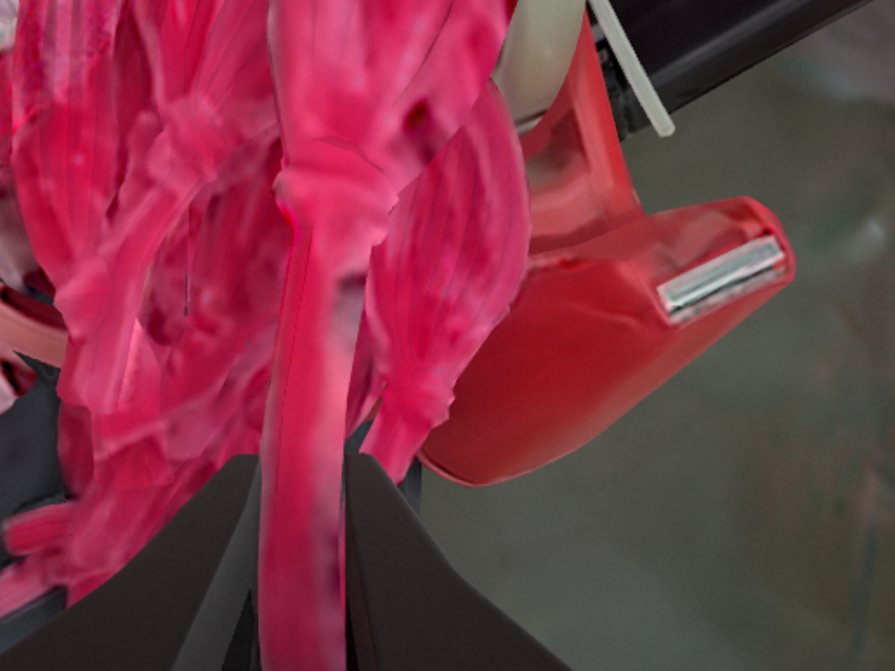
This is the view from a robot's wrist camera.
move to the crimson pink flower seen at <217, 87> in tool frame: 0.6 inches left, 0.9 inches up and 3.0 inches forward.
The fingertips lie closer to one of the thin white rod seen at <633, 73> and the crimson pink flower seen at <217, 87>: the crimson pink flower.
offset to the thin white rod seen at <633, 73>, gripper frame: 4.1 inches right, 0.9 inches down and 9.8 inches forward.
